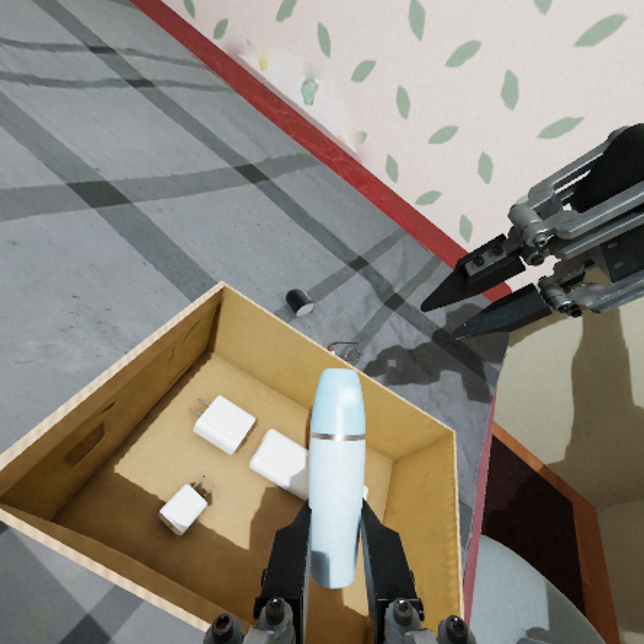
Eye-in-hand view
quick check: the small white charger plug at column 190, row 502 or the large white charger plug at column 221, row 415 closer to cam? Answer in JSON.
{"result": "small white charger plug"}

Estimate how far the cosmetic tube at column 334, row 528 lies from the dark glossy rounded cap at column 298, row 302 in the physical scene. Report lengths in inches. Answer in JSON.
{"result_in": 14.5}

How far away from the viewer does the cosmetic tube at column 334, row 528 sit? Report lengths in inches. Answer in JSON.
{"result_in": 4.7}

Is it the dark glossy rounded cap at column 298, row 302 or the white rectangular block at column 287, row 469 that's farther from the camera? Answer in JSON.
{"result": "dark glossy rounded cap"}

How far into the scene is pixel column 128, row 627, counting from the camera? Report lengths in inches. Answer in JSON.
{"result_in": 8.4}

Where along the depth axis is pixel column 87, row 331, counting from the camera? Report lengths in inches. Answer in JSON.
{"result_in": 13.1}

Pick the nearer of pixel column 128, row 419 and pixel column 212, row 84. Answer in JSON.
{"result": "pixel column 128, row 419"}

